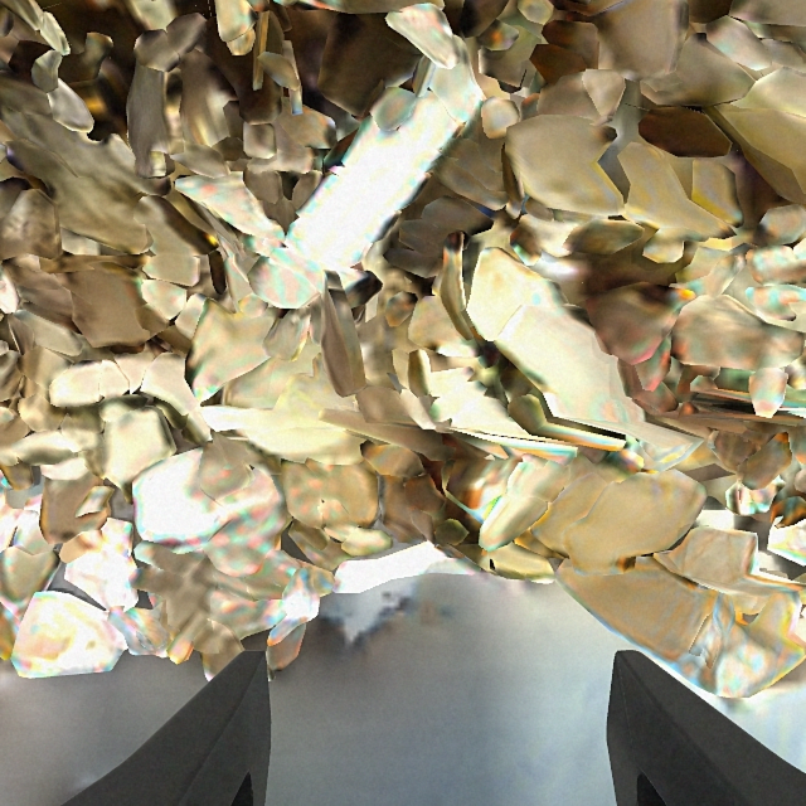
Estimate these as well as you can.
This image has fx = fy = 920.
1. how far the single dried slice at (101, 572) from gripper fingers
I estimate 15.3 cm.
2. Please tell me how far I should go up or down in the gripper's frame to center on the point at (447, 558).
For the arm to point straight at the point at (447, 558), its up/down shift in the gripper's frame is 5.3 cm down.
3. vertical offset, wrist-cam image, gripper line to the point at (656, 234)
Roughly 3.6 cm up.
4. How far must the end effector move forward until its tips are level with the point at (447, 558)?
10.9 cm forward.
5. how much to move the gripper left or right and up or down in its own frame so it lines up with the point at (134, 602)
In the tool frame, pointing the fingers straight at the point at (134, 602) calls for a shift of 7.6 cm to the left and 6.6 cm down.
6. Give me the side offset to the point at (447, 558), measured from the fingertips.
0.7 cm to the right.
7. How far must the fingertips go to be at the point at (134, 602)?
The fingertips are 14.8 cm from the point at (134, 602).
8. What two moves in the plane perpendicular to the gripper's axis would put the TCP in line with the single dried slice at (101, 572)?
The sideways and vertical offset from the gripper's axis to the single dried slice at (101, 572) is 8.4 cm to the left and 5.9 cm down.
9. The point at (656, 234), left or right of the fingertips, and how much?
For the point at (656, 234): 4.7 cm to the right.
